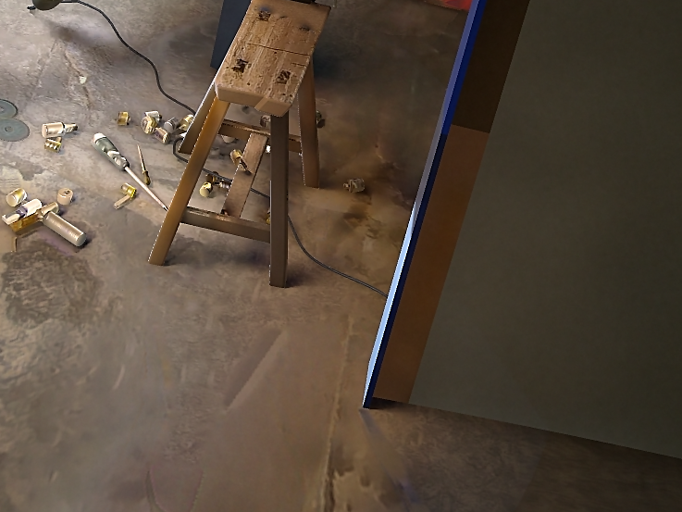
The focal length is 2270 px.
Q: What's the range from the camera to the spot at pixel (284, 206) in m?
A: Approximately 4.29 m.
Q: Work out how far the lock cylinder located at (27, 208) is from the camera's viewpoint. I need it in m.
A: Approximately 4.40 m.
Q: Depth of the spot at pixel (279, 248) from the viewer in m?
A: I'd say 4.33 m.
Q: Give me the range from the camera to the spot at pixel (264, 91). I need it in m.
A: Estimated at 4.14 m.
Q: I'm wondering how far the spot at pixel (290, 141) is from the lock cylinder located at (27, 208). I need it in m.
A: The distance is about 0.57 m.
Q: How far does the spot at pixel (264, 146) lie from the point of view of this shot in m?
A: The camera is 4.57 m from the spot at pixel (264, 146).
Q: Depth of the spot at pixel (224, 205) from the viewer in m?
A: Maybe 4.36 m.
